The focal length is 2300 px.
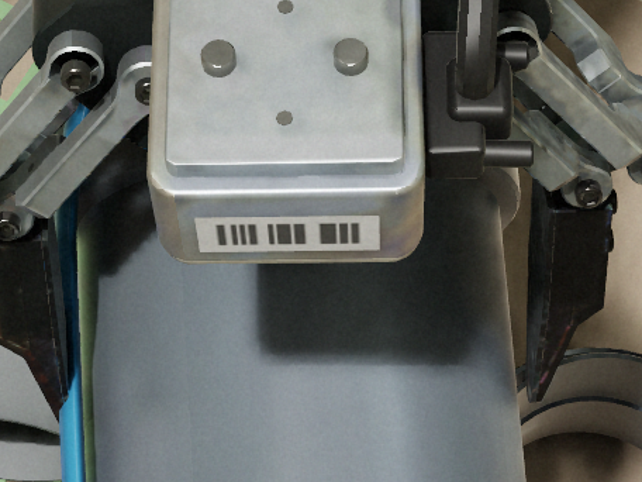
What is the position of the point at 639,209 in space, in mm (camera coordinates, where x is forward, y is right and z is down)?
(825, 115, -11)

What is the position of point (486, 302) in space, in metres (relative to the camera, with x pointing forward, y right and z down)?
(0.483, 0.035, 0.013)

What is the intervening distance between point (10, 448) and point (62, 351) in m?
0.32

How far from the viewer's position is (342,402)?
454 millimetres

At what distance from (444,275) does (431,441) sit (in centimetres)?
3.7

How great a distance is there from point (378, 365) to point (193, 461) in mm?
41

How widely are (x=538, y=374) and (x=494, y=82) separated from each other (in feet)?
0.44

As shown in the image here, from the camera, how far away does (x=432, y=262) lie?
0.47 metres

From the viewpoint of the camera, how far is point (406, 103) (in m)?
0.35

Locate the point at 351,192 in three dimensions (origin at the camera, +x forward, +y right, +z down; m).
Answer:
(0.344, 0.005, -0.007)

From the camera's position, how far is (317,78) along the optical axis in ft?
1.14

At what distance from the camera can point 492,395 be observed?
1.560 ft

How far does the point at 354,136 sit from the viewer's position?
344 millimetres

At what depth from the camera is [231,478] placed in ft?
1.48

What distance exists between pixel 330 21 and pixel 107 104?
0.07 metres

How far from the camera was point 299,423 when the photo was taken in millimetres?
452

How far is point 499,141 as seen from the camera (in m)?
0.36
